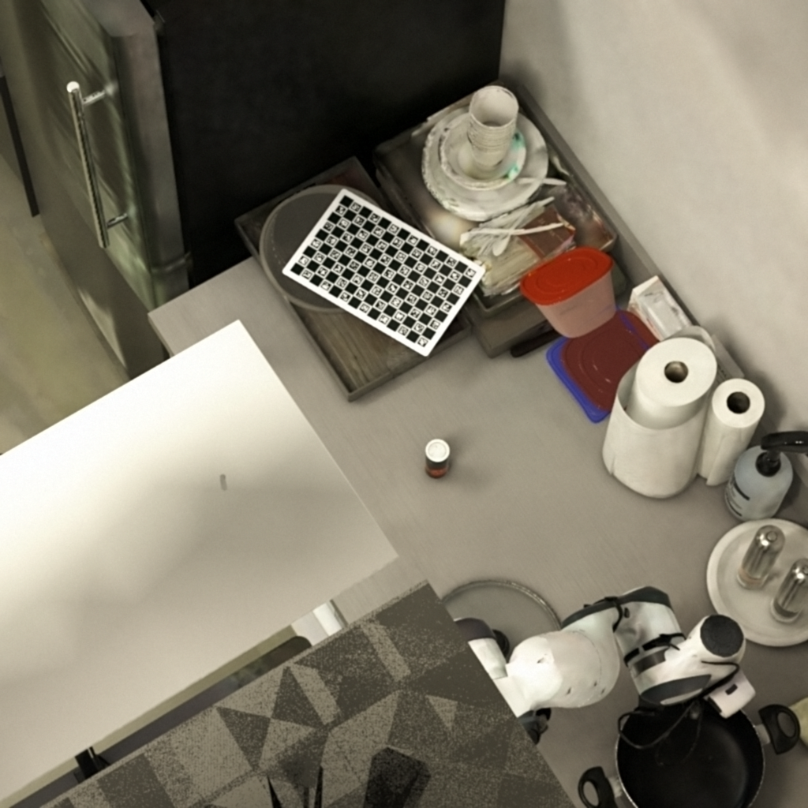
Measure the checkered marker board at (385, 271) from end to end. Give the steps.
Physical size ≈ 30.1 cm
Opposite edges: (312, 229), (456, 313)
Size in the image = √((456 - 312)² + (313 - 229)²) = 167 px
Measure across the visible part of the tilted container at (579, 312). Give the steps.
Physical size ≈ 12.3 cm
Opposite edges: (550, 323), (613, 295)
Size in the image = √((613 - 550)² + (323 - 295)²) = 69 px
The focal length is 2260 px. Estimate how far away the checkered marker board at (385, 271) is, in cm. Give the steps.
Depth = focal length · physical size / size in the image = 2260 · 30.1 / 167 = 407.3 cm
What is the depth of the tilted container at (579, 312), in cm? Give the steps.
Depth = focal length · physical size / size in the image = 2260 · 12.3 / 69 = 402.9 cm
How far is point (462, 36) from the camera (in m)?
3.998
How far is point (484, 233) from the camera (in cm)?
402.4
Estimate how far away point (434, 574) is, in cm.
388.7
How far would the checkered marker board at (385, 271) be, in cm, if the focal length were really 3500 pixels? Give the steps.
Depth = focal length · physical size / size in the image = 3500 · 30.1 / 167 = 630.8 cm
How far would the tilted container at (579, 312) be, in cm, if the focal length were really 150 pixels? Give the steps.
Depth = focal length · physical size / size in the image = 150 · 12.3 / 69 = 26.7 cm
